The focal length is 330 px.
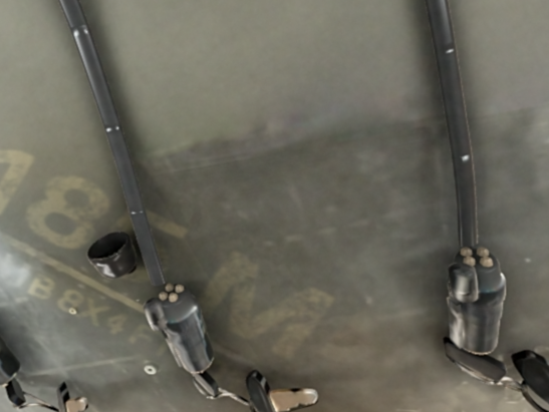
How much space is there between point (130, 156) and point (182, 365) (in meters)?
0.11

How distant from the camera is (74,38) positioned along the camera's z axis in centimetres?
11.0

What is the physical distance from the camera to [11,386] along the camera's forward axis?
19.9cm

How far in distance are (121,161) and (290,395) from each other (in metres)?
0.14

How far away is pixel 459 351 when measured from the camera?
16.9cm

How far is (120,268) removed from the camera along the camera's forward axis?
0.474ft

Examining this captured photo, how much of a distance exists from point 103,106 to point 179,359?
131 mm

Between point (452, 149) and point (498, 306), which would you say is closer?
point (452, 149)

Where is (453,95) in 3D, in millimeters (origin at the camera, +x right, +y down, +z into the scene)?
(60, -39, 114)

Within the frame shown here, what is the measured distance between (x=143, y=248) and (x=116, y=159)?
0.04 metres

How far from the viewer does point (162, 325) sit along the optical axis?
0.15 m

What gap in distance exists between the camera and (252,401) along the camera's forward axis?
0.19m

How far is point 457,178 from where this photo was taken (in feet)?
0.41

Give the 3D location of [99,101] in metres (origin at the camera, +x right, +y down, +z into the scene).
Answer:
(-0.070, -0.042, 0.120)

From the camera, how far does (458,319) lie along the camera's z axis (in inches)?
5.92
